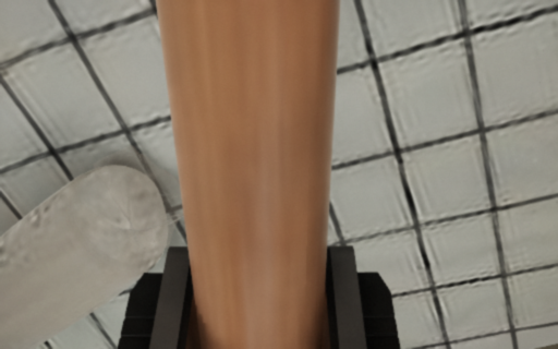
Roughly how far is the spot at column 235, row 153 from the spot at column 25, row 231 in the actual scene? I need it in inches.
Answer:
8.4 in
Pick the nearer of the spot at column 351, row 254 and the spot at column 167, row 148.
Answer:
the spot at column 351, row 254
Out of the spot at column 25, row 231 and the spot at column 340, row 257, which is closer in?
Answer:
the spot at column 340, row 257
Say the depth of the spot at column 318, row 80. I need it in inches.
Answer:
3.3 in
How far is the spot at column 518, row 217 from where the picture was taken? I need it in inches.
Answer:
11.7 in
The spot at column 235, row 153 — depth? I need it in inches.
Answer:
3.3 in
